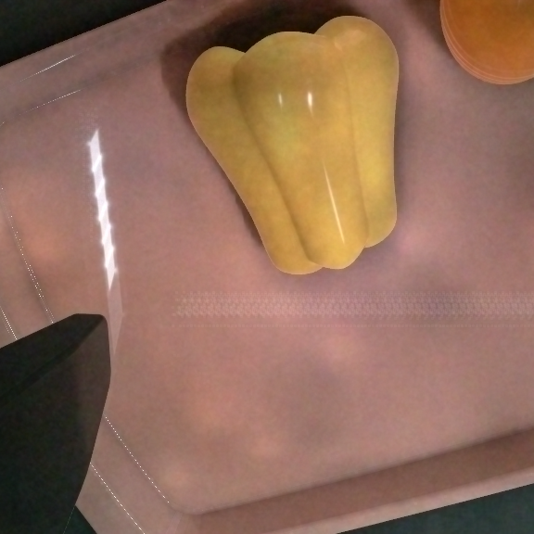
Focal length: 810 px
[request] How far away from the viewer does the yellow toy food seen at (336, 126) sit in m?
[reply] 0.171
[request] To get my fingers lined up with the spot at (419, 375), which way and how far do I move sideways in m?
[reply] right by 0.026
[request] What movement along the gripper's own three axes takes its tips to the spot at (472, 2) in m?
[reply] right by 0.026, up by 0.041, forward by 0.066
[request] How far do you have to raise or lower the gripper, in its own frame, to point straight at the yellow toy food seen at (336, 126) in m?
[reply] up by 0.015
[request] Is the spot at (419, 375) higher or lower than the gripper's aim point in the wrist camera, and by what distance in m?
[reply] down by 0.059
